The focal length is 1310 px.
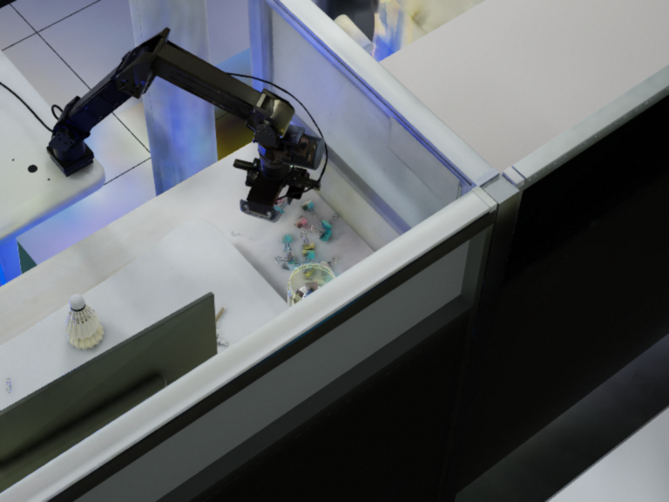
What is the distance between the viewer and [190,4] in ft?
8.275

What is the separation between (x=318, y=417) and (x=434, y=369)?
290 mm

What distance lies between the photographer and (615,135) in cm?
218.4

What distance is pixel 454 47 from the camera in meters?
2.793

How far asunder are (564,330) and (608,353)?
14.88 inches

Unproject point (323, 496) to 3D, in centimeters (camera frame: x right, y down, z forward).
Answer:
(-2.0, 44.5, 237.1)

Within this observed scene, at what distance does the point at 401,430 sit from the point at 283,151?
22.08 inches

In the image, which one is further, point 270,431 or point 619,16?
point 619,16

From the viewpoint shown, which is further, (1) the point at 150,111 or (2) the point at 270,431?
(1) the point at 150,111

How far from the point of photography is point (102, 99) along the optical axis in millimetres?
2343

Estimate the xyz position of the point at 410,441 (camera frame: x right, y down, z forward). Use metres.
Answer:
(0.144, 0.361, 2.477)

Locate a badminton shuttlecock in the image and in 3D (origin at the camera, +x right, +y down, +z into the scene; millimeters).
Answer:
(70, 327), at (-451, 130, 2237)

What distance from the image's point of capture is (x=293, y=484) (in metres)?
2.238

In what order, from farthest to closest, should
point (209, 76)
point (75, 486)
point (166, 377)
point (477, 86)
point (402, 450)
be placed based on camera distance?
1. point (477, 86)
2. point (402, 450)
3. point (209, 76)
4. point (166, 377)
5. point (75, 486)

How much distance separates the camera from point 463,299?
2.224 metres

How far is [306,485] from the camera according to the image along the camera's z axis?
2277 millimetres

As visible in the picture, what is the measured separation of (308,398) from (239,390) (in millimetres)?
268

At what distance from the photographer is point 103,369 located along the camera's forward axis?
72.05 inches
